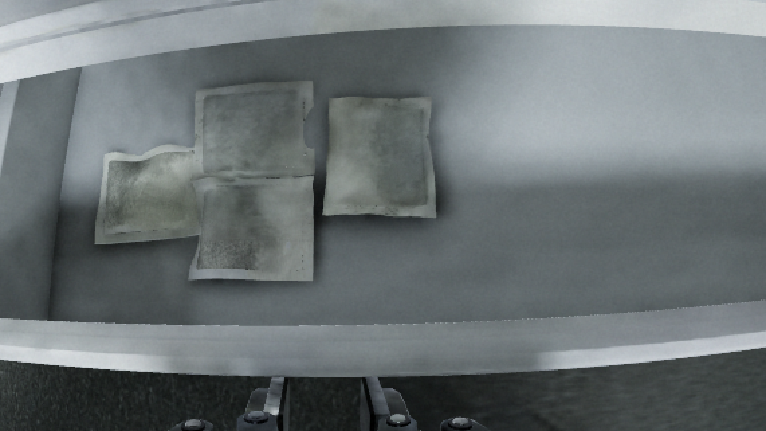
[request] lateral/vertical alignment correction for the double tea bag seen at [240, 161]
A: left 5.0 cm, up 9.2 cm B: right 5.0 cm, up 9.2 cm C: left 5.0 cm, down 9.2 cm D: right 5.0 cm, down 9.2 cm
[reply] A
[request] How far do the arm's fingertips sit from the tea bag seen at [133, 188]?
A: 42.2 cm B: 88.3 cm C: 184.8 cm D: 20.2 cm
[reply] D
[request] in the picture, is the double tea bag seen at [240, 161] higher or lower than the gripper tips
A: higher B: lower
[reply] A
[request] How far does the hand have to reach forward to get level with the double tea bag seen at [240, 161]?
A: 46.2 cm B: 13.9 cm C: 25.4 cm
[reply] B
